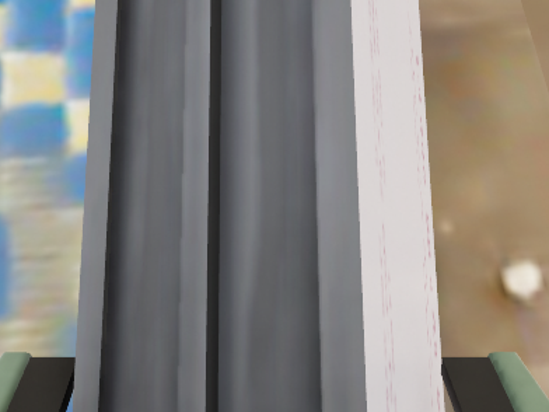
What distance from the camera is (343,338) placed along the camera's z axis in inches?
3.91

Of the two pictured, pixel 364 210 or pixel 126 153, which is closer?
pixel 364 210

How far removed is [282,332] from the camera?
124 mm

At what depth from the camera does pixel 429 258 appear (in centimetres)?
17.0

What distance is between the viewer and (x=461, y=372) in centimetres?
13.8

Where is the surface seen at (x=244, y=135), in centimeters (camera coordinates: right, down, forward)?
(-0.5, -1.1, 13.3)

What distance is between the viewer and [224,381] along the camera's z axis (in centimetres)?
12.5

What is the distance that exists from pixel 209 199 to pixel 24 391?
40mm

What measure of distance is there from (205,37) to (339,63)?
33 millimetres

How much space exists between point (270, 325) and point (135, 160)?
0.034m

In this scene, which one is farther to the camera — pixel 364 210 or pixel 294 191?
pixel 294 191

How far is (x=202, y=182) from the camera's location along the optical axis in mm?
128

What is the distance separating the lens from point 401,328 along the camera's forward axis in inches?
4.98

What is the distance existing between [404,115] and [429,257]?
3.2cm

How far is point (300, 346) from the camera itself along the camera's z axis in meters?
0.123

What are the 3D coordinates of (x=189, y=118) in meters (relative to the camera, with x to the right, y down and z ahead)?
(-0.013, -0.013, 0.131)

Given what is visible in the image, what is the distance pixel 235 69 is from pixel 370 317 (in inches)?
1.99

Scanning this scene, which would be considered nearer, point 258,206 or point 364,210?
point 364,210

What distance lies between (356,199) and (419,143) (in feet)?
0.237

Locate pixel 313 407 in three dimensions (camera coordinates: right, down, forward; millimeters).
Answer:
(5, 27, 120)

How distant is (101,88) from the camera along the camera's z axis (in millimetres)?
137
